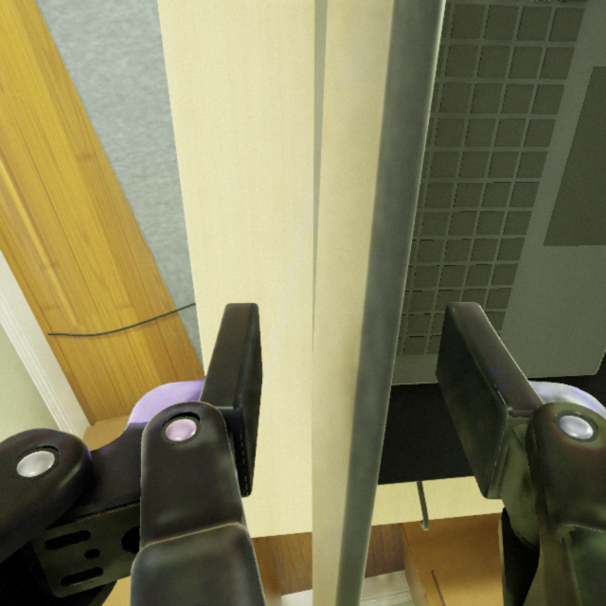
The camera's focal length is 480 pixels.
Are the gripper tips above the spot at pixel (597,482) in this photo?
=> Yes
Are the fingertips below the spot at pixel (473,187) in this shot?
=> Yes
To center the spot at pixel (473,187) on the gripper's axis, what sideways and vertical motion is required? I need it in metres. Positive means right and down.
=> (0.096, 0.016)
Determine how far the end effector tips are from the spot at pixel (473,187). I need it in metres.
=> 0.222
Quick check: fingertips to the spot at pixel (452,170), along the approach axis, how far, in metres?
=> 0.198
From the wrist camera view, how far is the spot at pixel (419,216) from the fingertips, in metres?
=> 0.209
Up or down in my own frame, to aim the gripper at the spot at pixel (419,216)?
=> down
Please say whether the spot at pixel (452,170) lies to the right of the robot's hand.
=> Yes
